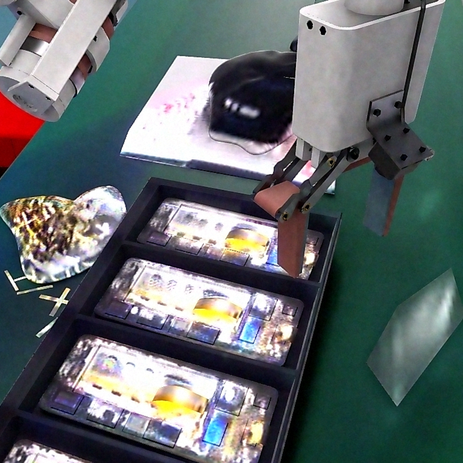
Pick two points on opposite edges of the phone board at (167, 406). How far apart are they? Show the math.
True span ≈ 15.9 cm
Endpoints: (55, 374), (268, 436)
Apparent span = √((268 - 55)² + (436 - 374)²) = 222 px
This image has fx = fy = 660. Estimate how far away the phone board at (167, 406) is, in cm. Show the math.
Depth = focal length · true span / apparent span = 660 · 15.9 / 222 = 47.3 cm
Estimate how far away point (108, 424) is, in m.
0.45
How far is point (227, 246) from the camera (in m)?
0.60
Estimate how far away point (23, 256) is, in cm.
64.6
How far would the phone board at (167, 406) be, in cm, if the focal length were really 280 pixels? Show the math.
Depth = focal length · true span / apparent span = 280 · 15.9 / 222 = 20.1 cm
